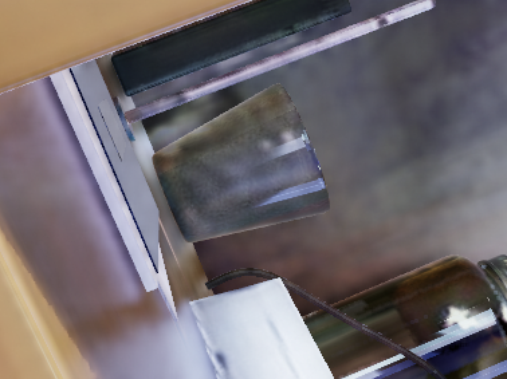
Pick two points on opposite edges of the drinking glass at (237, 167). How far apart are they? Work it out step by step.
Actual size ~ 6.0 cm
Opposite edges: (217, 117), (261, 227)
Size in the image = sqrt((261 - 217)**2 + (227 - 117)**2) = 118 px
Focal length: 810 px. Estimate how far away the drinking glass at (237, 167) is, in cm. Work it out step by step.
Distance from the camera = focal length * actual size / size in the image = 810 * 6.0 / 118 = 41.2 cm
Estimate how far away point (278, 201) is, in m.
0.399
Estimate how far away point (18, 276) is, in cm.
8.4
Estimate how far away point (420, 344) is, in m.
0.426
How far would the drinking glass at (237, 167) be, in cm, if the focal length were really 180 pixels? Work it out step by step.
Distance from the camera = focal length * actual size / size in the image = 180 * 6.0 / 118 = 9.2 cm
